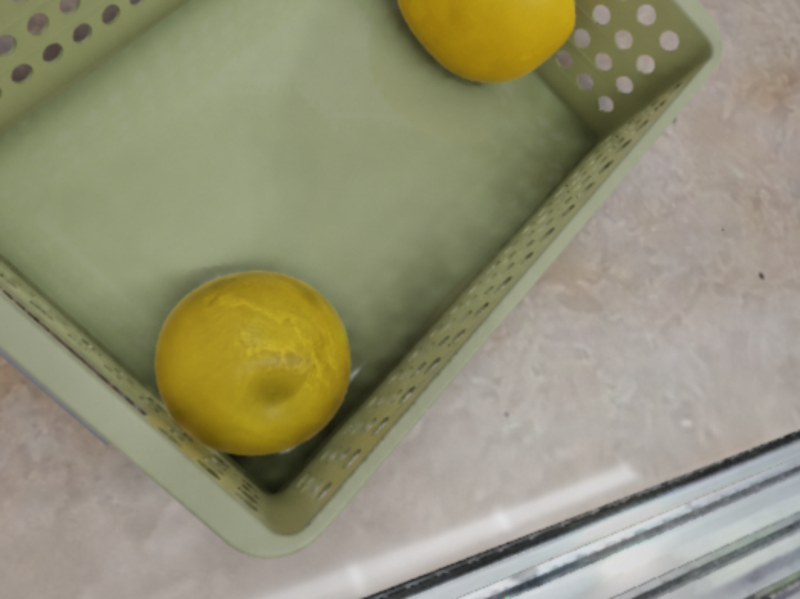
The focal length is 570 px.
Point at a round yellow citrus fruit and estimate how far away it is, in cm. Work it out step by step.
Position in the image: (254, 384)
Edges: (154, 362), (350, 362)
Size in the image = 350 - 154 = 196 px
True size ~ 7.1 cm
Distance = focal length * true size / size in the image = 570 * 7.1 / 196 = 20.6 cm
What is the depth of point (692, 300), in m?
0.34
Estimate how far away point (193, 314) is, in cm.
20.0
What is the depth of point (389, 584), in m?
0.26
